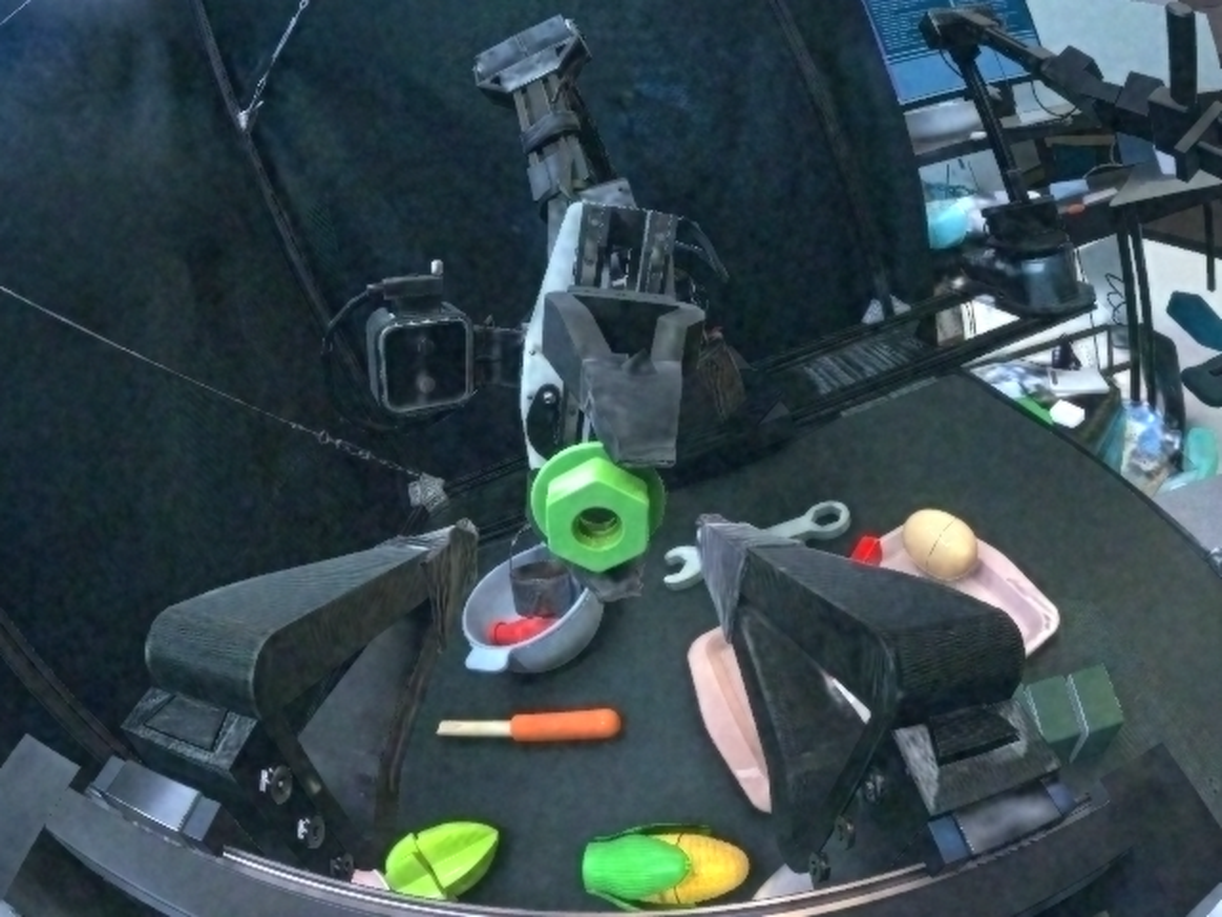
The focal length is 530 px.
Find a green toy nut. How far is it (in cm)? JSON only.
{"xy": [564, 501], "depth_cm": 12.3}
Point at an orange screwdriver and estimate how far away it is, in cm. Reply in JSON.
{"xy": [594, 723], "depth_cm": 31.5}
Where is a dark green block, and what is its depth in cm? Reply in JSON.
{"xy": [1064, 726], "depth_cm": 15.9}
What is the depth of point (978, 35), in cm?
35.7
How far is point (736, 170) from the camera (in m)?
0.611
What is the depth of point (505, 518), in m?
0.621
